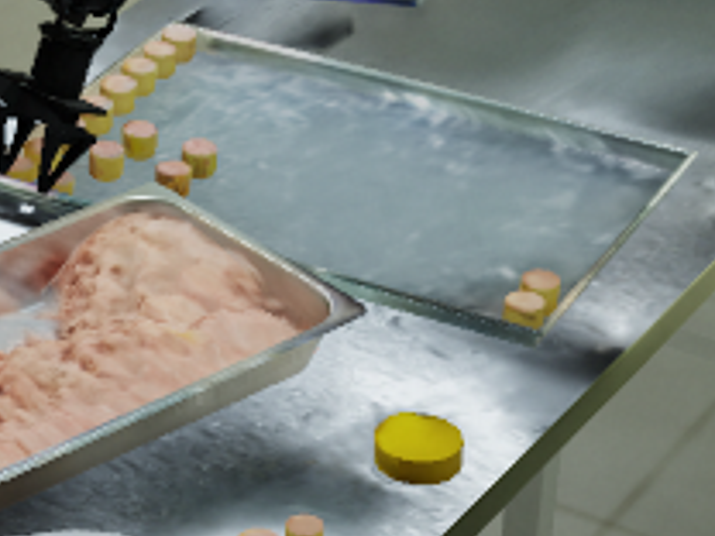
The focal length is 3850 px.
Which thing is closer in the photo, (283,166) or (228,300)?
(228,300)

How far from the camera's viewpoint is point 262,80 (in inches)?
169.68

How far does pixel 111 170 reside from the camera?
160.71 inches

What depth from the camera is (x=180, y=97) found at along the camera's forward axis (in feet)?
13.988

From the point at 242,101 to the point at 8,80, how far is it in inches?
18.47

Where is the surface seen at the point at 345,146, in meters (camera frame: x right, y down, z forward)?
(-0.013, -0.133, 4.193)

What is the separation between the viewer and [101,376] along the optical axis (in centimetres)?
367.6

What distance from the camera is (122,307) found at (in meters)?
3.833

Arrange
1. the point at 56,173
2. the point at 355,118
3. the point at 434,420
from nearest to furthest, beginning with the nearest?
the point at 434,420, the point at 56,173, the point at 355,118

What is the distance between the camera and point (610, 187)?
415.0 centimetres

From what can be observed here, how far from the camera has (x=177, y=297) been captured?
3.821 m

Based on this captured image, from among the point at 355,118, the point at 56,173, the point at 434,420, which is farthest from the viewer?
the point at 355,118

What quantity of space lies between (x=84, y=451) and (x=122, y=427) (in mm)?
45

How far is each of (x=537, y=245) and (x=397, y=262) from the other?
0.512 ft

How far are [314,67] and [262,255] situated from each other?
0.513 metres

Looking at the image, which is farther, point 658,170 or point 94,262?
point 658,170

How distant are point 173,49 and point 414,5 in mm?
340

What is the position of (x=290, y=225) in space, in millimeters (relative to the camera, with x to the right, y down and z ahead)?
(-70, -45, 4039)

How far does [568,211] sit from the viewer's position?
4.100 m

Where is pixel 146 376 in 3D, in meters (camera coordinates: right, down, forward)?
(-0.202, 0.104, 3.685)

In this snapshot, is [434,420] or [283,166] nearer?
[434,420]

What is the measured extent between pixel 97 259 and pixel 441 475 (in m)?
0.454

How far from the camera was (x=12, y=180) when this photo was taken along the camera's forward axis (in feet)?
13.209
